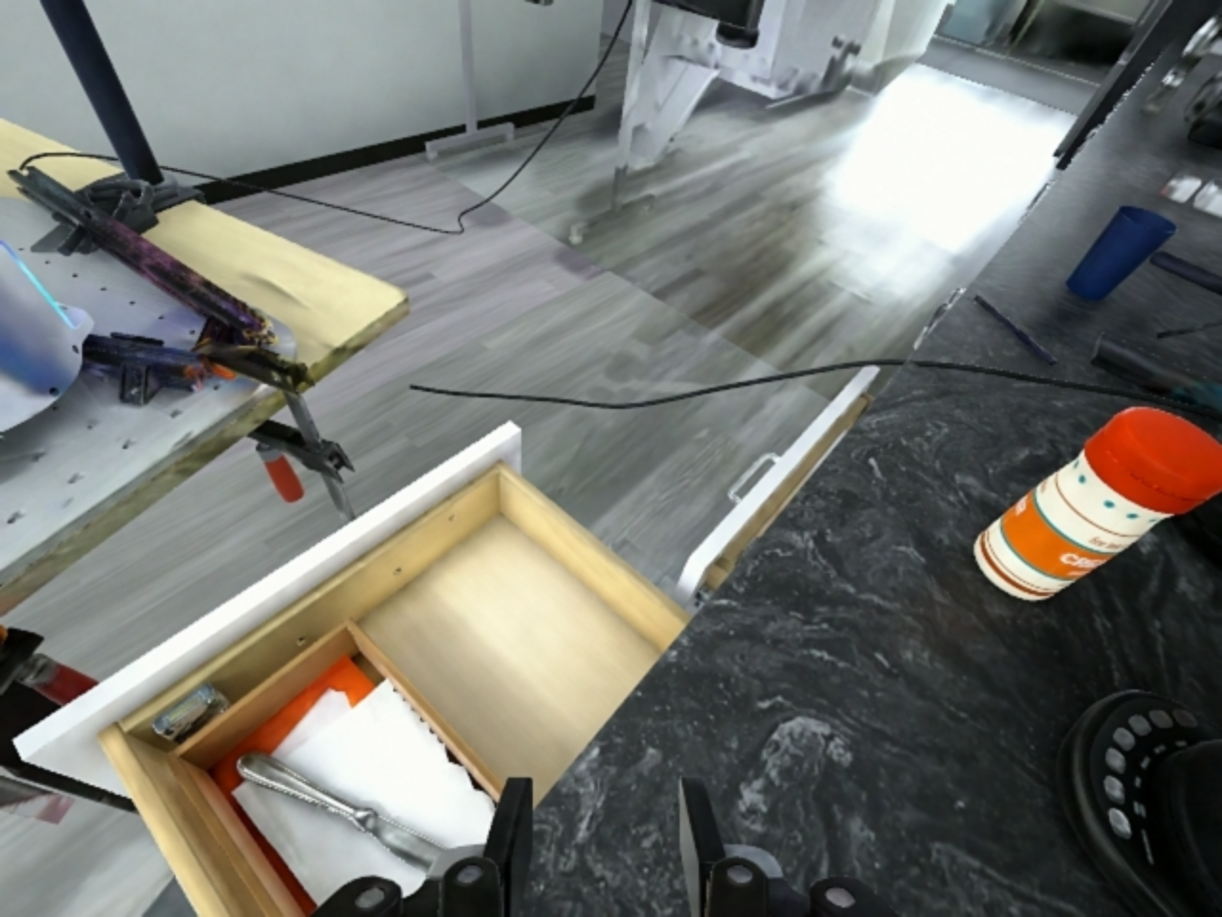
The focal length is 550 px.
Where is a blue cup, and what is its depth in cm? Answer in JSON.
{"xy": [1140, 241], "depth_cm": 79.2}
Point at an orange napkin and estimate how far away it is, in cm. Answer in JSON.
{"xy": [338, 682], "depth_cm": 49.7}
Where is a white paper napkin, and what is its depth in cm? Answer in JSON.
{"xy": [380, 755], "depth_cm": 46.4}
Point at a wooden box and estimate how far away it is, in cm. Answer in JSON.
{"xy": [254, 875], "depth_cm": 36.6}
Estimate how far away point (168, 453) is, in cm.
43.0
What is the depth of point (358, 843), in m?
0.42
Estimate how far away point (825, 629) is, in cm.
44.0
